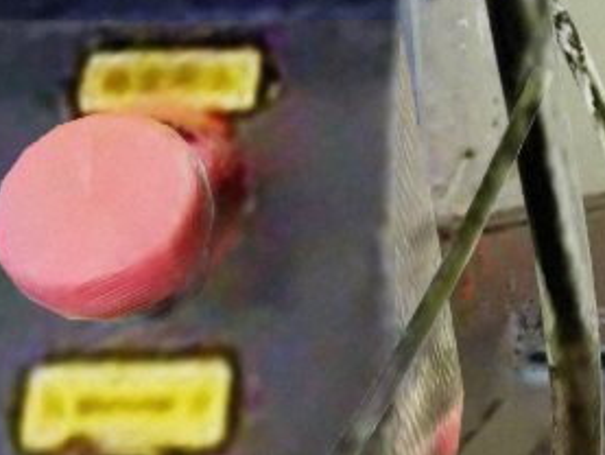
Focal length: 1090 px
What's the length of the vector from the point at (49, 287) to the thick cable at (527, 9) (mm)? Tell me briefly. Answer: Between the point at (49, 287) and the thick cable at (527, 9), the distance is 98 mm.
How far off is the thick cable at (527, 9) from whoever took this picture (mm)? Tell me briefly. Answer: The camera is separated from the thick cable at (527, 9) by 191 mm.
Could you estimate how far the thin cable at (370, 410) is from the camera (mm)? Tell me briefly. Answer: The thin cable at (370, 410) is at a depth of 175 mm.
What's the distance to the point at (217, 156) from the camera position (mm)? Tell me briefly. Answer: The z-distance from the camera to the point at (217, 156) is 243 mm.
